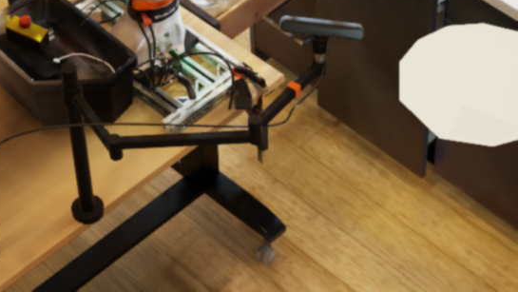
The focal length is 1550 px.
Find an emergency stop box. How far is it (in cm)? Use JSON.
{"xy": [40, 40], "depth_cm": 376.9}
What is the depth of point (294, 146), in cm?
471.3
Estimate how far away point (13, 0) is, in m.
3.882
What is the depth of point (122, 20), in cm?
385.6
